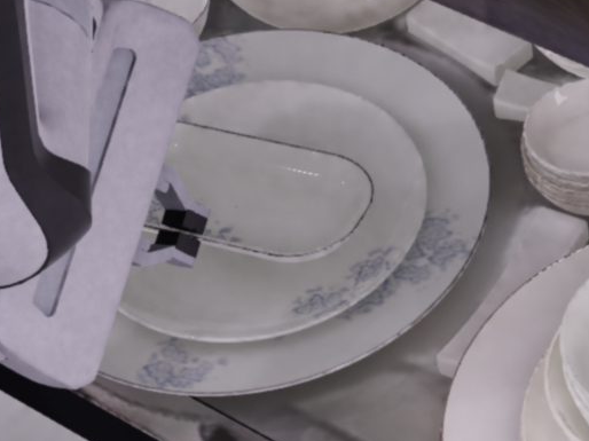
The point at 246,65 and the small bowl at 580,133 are 0.21 metres apart.
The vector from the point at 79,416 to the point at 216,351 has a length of 0.10 metres.
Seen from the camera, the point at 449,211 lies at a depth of 1.55 metres.
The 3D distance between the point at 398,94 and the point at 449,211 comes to 0.10 metres.
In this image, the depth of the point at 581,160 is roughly 1.55 metres.
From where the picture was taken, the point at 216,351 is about 1.51 metres away.
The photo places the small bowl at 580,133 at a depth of 1.56 metres.
